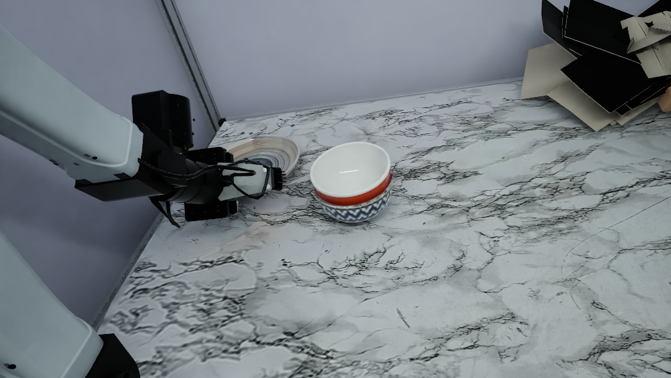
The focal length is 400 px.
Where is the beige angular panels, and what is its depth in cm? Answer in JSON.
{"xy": [622, 61], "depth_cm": 66.3}
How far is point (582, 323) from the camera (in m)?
0.419
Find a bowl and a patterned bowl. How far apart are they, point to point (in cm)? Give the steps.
Bowl: at (358, 168), depth ≈ 63.3 cm
Patterned bowl: at (351, 211), depth ≈ 55.3 cm
Difference across the image ≈ 6.5 cm
Depth difference = 63.3 - 55.3 = 8.0 cm
Straight-line distance = √(difference across the image² + depth difference²) = √(6.5² + 8.0²) = 10.3 cm
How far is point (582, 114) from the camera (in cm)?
68.7
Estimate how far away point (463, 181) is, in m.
0.638
